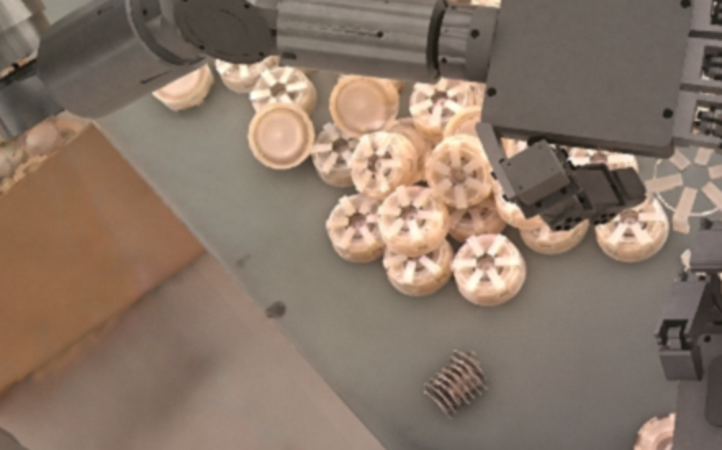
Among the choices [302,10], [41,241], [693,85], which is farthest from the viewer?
[41,241]

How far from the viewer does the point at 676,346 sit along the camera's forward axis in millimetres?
899

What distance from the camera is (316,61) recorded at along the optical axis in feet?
2.509

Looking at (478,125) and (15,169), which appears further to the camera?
(15,169)

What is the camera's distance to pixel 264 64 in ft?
4.519

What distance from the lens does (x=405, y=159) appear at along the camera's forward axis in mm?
1240

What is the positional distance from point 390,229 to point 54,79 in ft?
1.301

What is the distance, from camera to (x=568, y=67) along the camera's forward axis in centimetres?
71.7

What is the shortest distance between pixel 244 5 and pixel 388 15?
8.6 centimetres

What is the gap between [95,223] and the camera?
194.0 cm

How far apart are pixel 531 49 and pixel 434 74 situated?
65mm

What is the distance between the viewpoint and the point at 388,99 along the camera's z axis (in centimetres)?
126.1

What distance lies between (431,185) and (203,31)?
1.494 ft

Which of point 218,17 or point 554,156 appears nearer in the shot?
point 554,156

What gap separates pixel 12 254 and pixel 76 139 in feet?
0.700

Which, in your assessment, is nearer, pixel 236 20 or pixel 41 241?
pixel 236 20

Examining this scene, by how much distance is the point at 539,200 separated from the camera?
74.4 cm

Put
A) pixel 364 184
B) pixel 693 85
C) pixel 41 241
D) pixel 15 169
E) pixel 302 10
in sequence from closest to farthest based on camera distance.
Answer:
pixel 693 85 → pixel 302 10 → pixel 364 184 → pixel 41 241 → pixel 15 169

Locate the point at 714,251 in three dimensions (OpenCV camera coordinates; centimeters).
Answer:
(22.9, 1.7, 87.4)

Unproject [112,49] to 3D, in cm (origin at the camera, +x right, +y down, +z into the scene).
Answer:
(-15.7, -11.0, 86.5)

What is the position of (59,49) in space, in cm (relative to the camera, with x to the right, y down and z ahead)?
(-19.8, -11.5, 90.1)

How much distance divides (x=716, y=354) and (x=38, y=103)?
50.6 centimetres

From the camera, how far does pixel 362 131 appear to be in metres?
1.281
